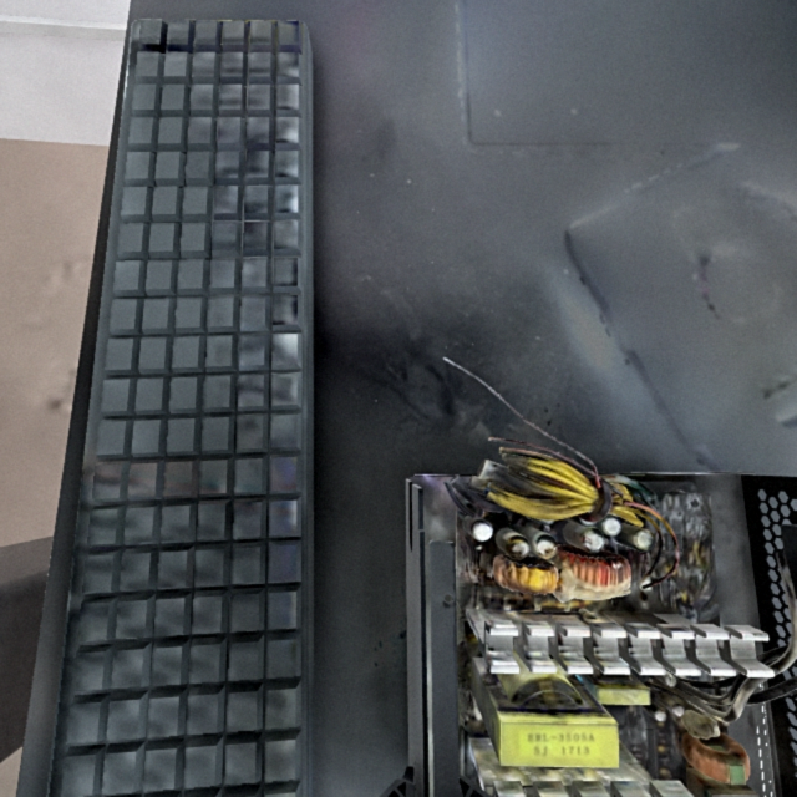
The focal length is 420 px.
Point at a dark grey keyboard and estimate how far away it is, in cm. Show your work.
Position in the image: (192, 191)
Edges: (89, 407), (313, 407)
Size in pixels = 313 - 89 = 224 px
Physical size ~ 10.8 cm
Distance = focal length * physical size / size in pixels = 420 * 10.8 / 224 = 20.2 cm
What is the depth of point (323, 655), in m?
0.206
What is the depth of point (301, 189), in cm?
22.3
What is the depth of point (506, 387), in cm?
22.8
